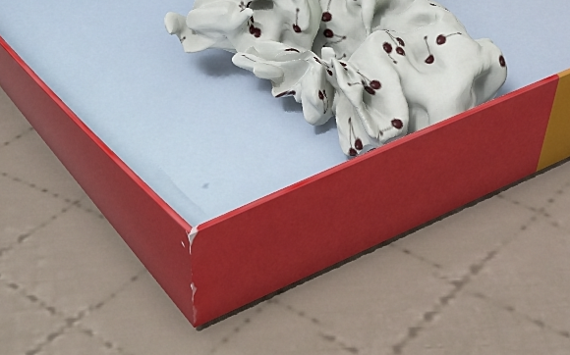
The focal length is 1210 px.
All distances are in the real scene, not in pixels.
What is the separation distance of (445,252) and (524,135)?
0.039 metres

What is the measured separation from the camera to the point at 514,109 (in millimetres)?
324

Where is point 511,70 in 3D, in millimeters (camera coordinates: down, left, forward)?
(-34, -70, 382)

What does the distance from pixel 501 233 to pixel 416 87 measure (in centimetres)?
4.6

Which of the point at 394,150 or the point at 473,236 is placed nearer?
the point at 394,150

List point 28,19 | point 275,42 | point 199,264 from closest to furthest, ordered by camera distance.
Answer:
point 199,264 < point 275,42 < point 28,19

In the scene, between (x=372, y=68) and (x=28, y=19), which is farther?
(x=28, y=19)

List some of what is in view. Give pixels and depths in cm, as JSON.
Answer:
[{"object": "white cherry print scrunchie", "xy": [338, 17], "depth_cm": 36.4}]

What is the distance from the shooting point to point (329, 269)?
32.3 centimetres

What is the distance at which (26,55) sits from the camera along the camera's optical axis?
15.41 inches

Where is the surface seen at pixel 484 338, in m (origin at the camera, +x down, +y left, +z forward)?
(0.040, -0.049, 0.307)

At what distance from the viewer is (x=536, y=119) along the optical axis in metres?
0.333

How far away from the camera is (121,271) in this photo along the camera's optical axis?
1.059 ft

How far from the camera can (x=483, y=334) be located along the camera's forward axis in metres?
0.308

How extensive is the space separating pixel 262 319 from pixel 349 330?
2.2 cm

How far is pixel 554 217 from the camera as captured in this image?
33.9 cm

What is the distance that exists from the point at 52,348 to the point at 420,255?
0.326 feet

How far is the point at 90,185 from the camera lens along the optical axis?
33.3cm
